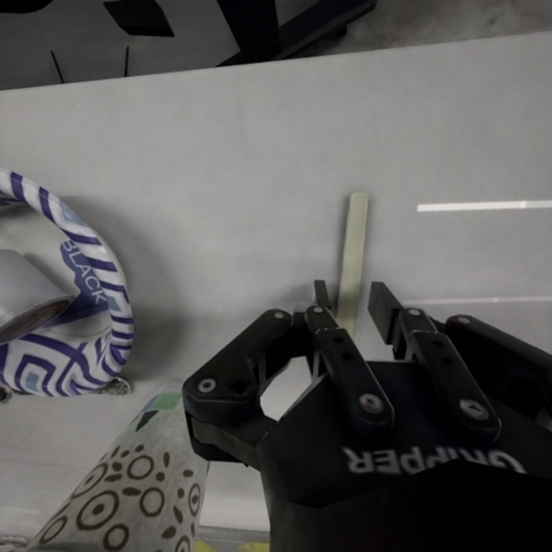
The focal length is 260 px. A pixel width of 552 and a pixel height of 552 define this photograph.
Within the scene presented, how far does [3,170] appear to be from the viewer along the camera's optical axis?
0.416ft

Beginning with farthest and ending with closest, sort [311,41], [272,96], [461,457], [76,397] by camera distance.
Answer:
[311,41] → [76,397] → [272,96] → [461,457]

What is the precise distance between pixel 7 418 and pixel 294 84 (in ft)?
1.251

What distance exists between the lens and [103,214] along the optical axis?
0.170 m

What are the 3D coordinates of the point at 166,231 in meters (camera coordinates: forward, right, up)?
(0.171, -0.072, 0.029)

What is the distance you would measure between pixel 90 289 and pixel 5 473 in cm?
28.7

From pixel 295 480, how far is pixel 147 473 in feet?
0.431

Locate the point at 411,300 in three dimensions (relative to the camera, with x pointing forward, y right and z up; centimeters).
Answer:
(17.4, 9.2, -1.7)

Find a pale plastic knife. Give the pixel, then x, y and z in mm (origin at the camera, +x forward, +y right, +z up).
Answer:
[356, 207], at (151, 47, 40)

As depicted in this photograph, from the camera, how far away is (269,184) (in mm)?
155

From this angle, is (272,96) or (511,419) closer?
(511,419)

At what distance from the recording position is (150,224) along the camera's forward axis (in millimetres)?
170

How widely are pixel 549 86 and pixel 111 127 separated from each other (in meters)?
0.233

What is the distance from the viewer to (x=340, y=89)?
0.444 feet

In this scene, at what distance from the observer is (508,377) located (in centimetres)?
9.5

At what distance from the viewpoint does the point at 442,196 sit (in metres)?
0.150

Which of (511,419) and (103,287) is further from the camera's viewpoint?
(103,287)

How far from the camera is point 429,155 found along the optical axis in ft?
0.469
